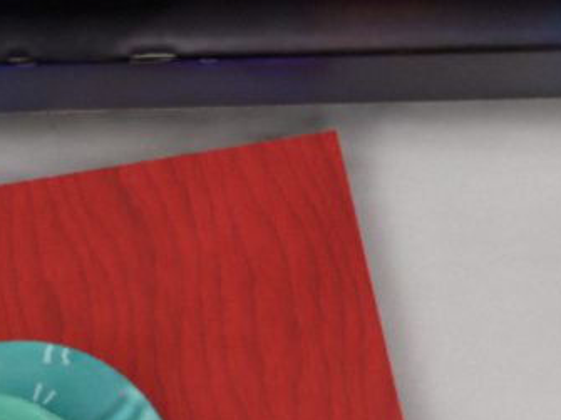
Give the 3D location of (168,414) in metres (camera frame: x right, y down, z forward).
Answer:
(-0.023, 0.042, 0.211)

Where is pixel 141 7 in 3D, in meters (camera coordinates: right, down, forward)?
(-0.029, -0.043, 0.217)

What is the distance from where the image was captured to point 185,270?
0.220 m

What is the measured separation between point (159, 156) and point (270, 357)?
0.055m

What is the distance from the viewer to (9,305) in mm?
214

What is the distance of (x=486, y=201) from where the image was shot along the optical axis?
243mm

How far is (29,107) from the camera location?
0.765ft

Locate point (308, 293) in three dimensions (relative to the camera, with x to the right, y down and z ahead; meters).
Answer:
(0.006, 0.018, 0.222)

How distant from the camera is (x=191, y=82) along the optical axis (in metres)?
0.226

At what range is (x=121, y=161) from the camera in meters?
0.237

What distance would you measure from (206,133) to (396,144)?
44 millimetres

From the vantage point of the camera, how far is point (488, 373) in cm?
23.1

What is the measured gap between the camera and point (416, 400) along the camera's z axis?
22.8cm

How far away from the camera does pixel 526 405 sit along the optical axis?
0.230m
